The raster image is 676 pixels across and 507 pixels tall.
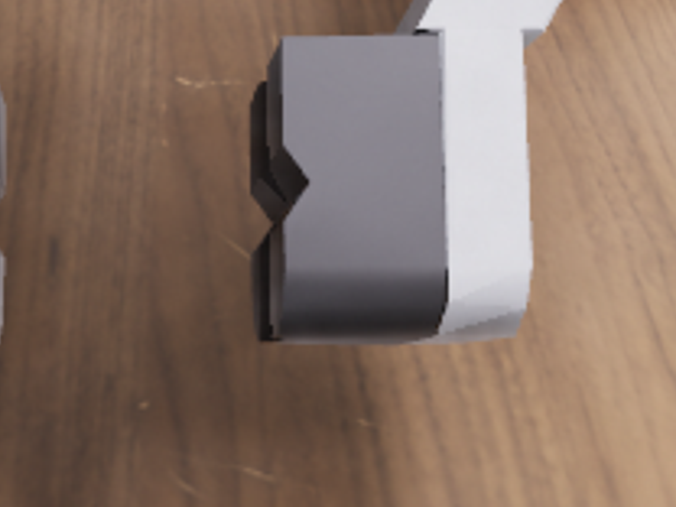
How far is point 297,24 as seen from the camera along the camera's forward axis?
405 millimetres

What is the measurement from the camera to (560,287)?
1.082 ft

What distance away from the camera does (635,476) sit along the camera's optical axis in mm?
289

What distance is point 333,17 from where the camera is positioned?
410 mm

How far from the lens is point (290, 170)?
79mm

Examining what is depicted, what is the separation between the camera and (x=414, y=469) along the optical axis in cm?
28.2

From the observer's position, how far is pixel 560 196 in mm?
356

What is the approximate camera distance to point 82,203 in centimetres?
33.2

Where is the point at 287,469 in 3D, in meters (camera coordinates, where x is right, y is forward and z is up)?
(-0.011, 0.277, -0.046)

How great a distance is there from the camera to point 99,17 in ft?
1.301
